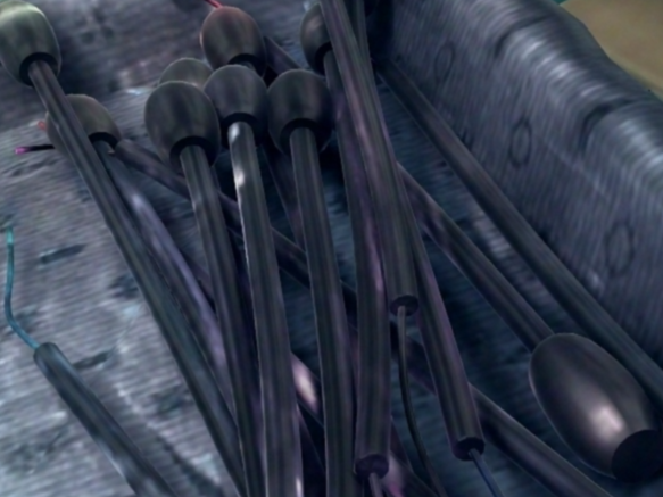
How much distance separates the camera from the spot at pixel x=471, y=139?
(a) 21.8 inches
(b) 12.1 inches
(b)
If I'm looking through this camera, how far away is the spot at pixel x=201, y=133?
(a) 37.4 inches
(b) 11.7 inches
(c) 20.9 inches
(b)
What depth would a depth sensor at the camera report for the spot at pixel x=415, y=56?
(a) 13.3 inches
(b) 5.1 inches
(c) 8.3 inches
(a)
